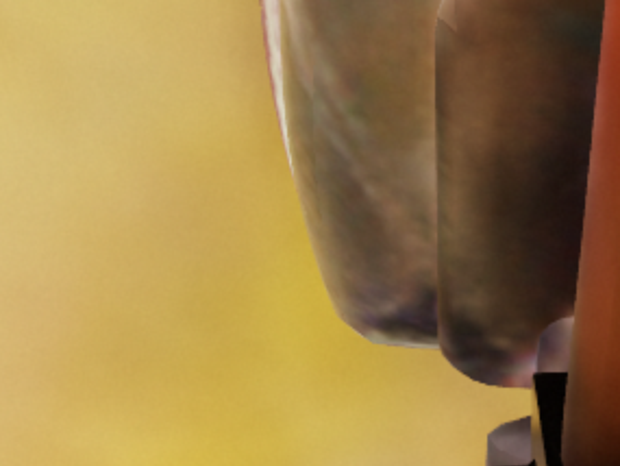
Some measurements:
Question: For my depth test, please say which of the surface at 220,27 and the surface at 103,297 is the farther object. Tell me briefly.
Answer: The surface at 103,297 is further.

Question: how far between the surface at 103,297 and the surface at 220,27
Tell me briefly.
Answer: Roughly 3.1 in in a straight line.

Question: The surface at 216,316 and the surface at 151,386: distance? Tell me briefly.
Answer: About 1.3 in.

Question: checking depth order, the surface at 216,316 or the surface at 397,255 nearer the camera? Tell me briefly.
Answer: The surface at 397,255 is nearer the lens.

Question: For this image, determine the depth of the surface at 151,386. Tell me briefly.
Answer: Estimated at 11.5 in.

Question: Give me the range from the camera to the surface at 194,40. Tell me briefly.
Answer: The camera is 8.8 in from the surface at 194,40.

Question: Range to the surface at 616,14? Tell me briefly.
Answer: It's 3.2 in away.

